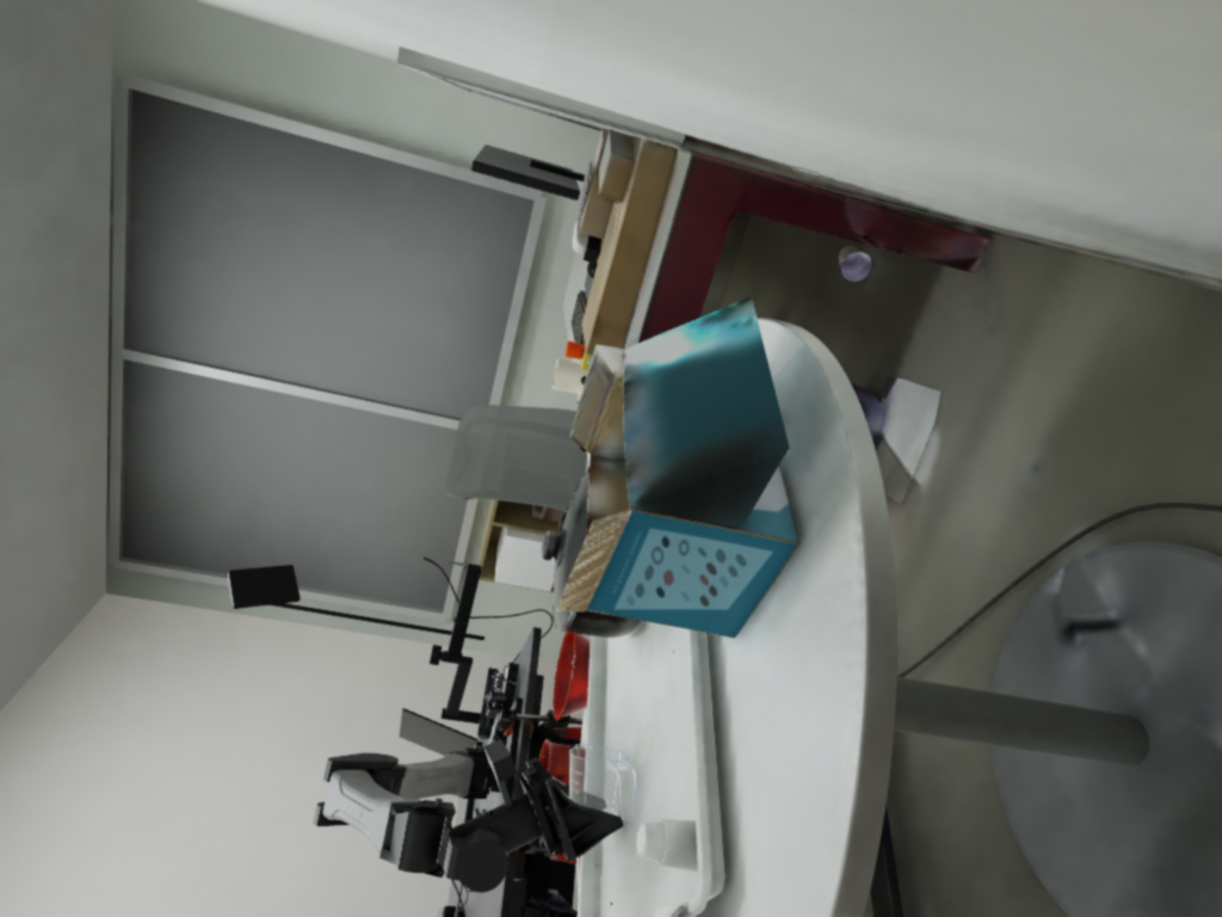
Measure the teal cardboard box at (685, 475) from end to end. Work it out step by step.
True span: about 31.5 cm
Opposite edges: (673, 626), (699, 318)
Span in pixels = sqrt((699 - 673)^2 + (626 - 318)^2) = 309 px
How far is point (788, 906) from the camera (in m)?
0.57
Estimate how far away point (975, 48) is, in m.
0.22
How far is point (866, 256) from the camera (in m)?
2.23
